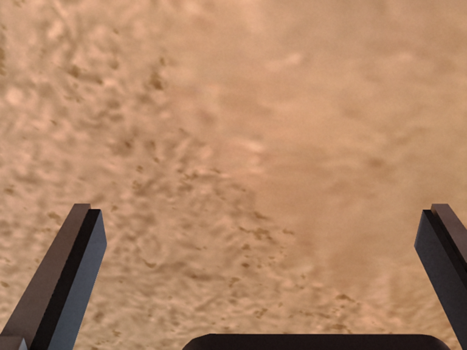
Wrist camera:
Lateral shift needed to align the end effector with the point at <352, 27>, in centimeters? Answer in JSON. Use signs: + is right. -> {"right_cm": 9.2}
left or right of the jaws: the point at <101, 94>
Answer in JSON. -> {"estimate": "left"}
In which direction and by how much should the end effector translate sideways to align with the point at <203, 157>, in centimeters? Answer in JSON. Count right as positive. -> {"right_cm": -3.6}
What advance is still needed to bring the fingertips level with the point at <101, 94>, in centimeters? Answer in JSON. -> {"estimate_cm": 31.2}
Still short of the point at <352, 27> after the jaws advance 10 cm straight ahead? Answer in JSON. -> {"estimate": true}
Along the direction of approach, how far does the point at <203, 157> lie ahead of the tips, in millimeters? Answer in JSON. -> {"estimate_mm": 312}
